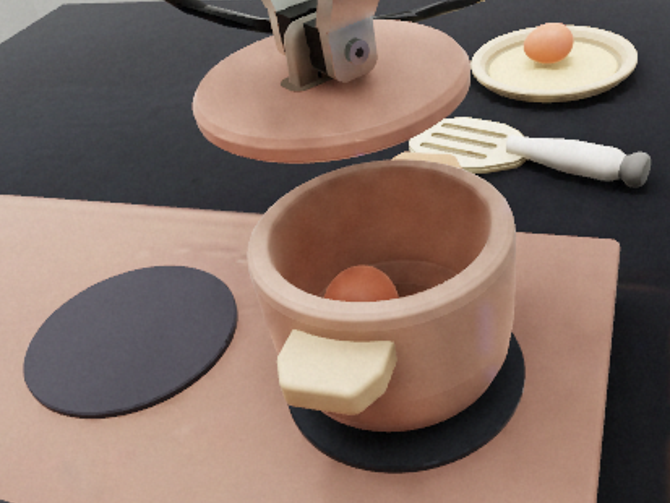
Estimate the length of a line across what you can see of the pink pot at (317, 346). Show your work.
Real span ≈ 10.8 cm
Edges: (361, 164), (426, 426)
Apparent span = √((426 − 361)² + (426 − 164)²) = 270 px
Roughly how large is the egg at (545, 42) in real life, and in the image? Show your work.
Real span ≈ 3.9 cm
Edges: (523, 42), (574, 42)
Apparent span = 574 − 523 = 51 px
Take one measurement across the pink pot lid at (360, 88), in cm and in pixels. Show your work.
Real span ≈ 9.5 cm
Edges: (198, 88), (468, 88)
Apparent span = 468 − 198 = 270 px
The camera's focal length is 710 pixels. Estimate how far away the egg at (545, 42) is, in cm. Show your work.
Depth = focal length × real span / apparent span = 710 × 3.9 / 51 = 54.3 cm
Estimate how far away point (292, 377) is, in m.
0.22
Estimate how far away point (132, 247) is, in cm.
39.3
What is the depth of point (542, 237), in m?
0.36
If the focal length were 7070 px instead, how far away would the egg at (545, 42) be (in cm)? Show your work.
Depth = focal length × real span / apparent span = 7070 × 3.9 / 51 = 540.6 cm
